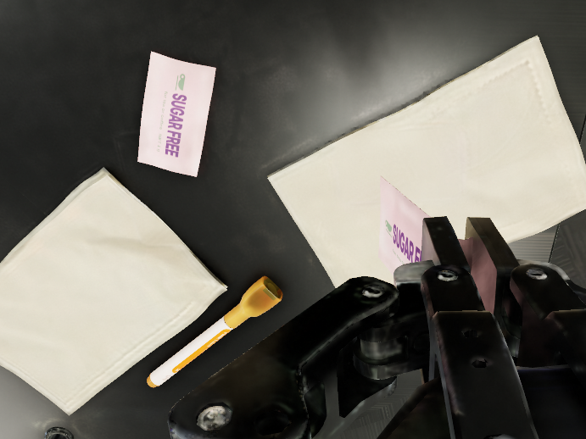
Q: What's nearer the camera in this picture, the beige rectangle located at 84,312 or the pink packet located at 190,98?
A: pink packet
Q: Which sits further from the lens, the point at 585,138 or the orange marker located at 209,336?
A: point at 585,138
Q: So how far is the orange marker located at 209,336 from the point at 562,268? (Unit: millimetres) Digits only.
A: 1298
Q: Does the point at 562,268 appear closer to the camera than the point at 571,187 in this picture? Answer yes or no.
A: No.
Q: Estimate the real-world distance between the pink packet located at 190,98 and the beige rectangle located at 84,312. (Unit: millimetres) Digits only.
A: 163
Q: i need the depth for the point at 135,73
(Unit: millimetres) Digits only.
A: 296
Q: I need to know: is the point at 7,52 over 170 mm from the camera? Answer yes or no.
A: Yes.
Q: Is the point at 207,200 farther from the camera than the point at 293,409, or is it the other way around?
A: point at 207,200
